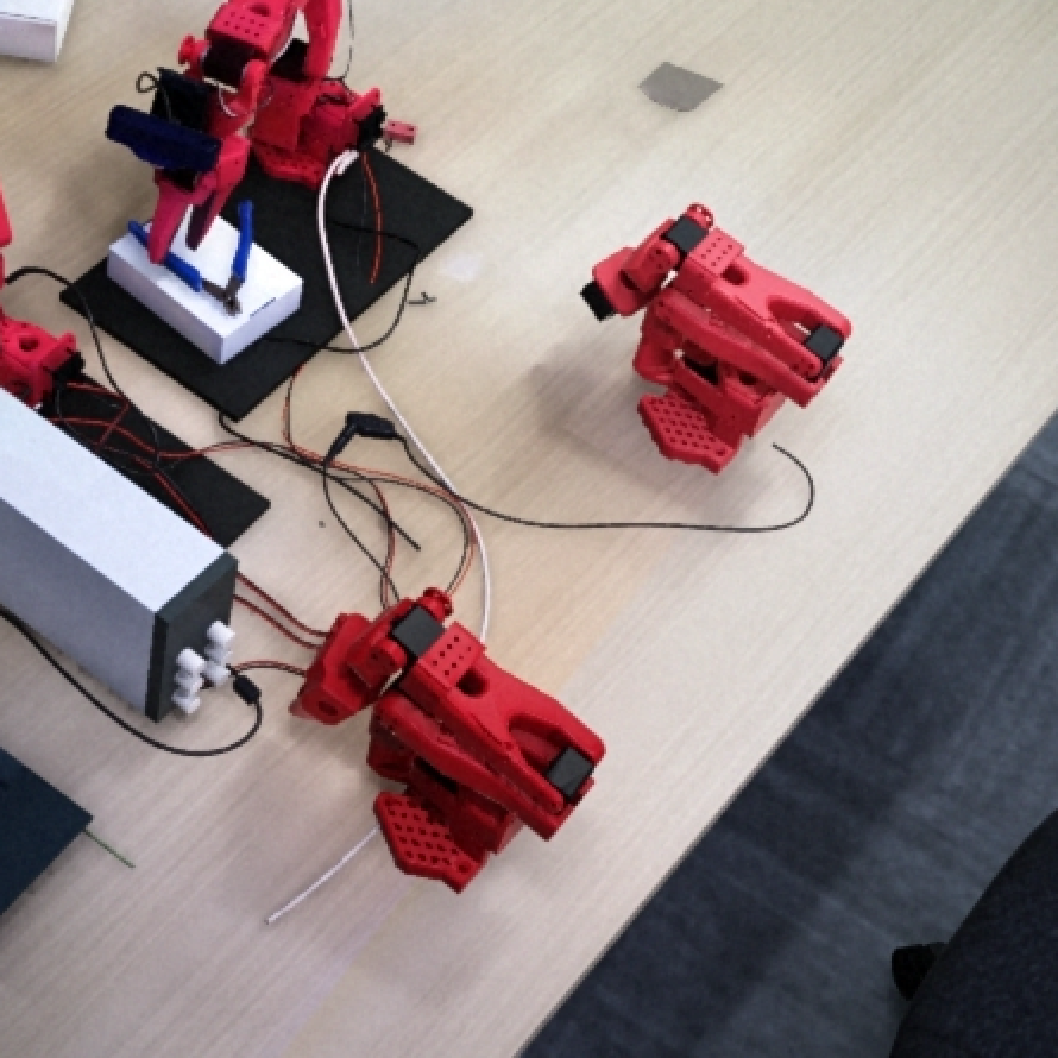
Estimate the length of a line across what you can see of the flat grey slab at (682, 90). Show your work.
True size ~ 5.9 cm
Edge pixels: (646, 76), (705, 99)
Size in the image = sqrt((705 - 646)**2 + (99 - 76)**2) = 63 px
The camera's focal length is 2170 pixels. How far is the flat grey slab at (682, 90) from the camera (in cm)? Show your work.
Depth = focal length * true size / size in the image = 2170 * 5.9 / 63 = 203.2 cm
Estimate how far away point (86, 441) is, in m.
1.622
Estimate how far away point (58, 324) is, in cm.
175.5
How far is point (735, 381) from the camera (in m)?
1.705
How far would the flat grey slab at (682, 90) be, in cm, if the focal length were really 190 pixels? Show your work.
Depth = focal length * true size / size in the image = 190 * 5.9 / 63 = 17.8 cm
